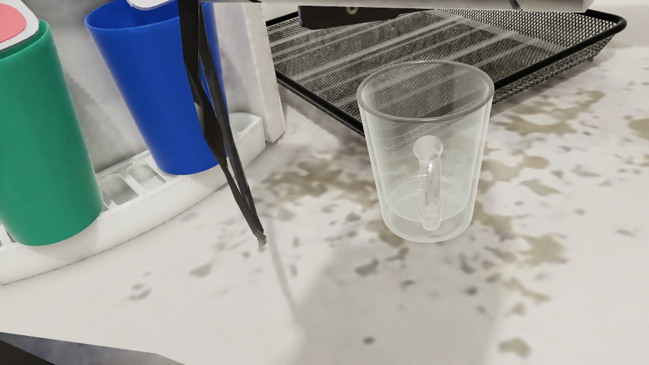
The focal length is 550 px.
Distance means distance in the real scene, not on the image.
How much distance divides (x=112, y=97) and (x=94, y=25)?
0.06 metres

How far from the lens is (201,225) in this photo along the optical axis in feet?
1.21

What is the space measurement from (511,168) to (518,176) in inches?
0.41

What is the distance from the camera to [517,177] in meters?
0.37

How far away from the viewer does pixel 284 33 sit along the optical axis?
637 millimetres

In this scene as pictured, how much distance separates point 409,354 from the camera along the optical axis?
0.865ft

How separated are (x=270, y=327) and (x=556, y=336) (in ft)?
0.46

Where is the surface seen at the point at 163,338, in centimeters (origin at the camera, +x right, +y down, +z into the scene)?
(-8.5, 8.3, 29.1)

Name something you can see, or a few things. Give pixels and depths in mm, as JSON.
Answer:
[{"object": "plain clear glass mug", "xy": [449, 122], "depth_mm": 268}, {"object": "black mesh tray", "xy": [308, 97], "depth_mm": 431}]

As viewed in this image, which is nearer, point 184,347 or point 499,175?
point 184,347

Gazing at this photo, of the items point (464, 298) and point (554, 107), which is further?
point (554, 107)

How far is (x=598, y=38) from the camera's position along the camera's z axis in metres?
0.45

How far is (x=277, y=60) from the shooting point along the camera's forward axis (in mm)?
586

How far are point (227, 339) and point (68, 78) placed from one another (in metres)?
0.20

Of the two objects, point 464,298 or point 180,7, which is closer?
point 180,7

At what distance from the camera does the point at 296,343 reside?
0.911 ft

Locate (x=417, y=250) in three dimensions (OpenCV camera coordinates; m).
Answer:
(0.054, 0.040, 0.321)

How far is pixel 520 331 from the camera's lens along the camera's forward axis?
26.6 cm
